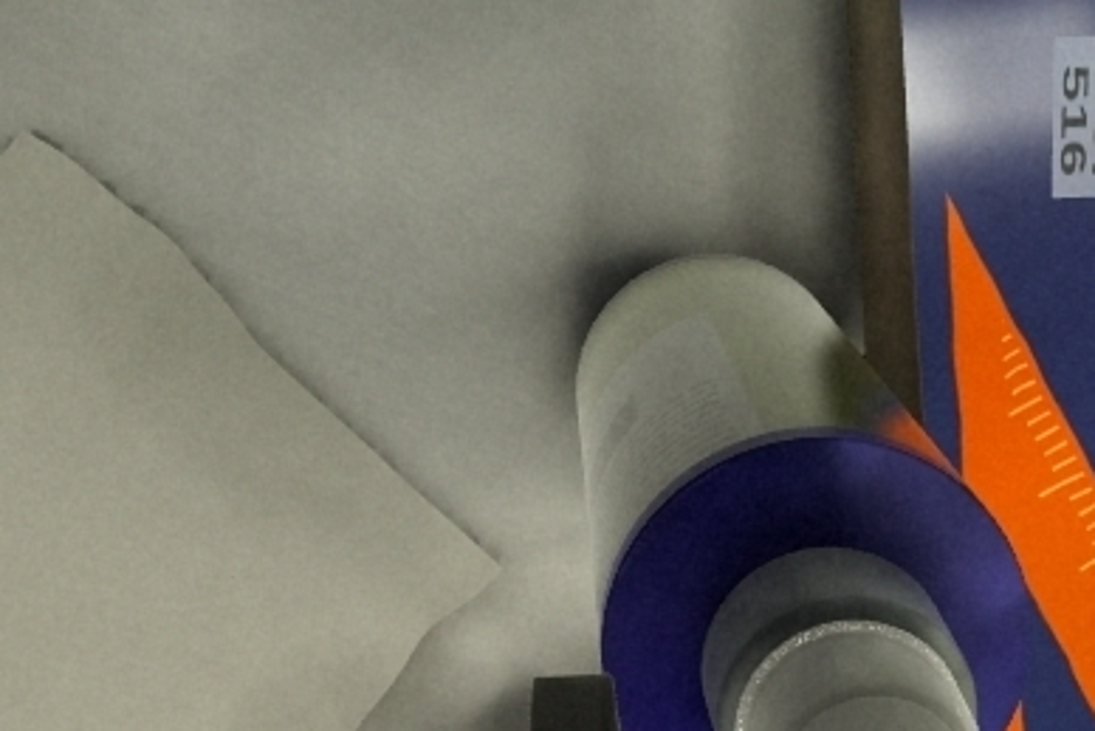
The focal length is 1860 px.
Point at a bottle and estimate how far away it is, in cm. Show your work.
Pixel: (825, 472)
Endpoints: (595, 597), (948, 461)
Size in the image = √((948 − 595)² + (597 − 461)²) = 378 px
Actual size ≈ 4.4 cm
Depth = focal length × actual size / size in the image = 1860 × 4.4 / 378 = 21.7 cm
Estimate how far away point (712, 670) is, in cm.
20.2
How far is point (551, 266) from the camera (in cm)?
34.4
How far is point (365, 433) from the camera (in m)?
0.350
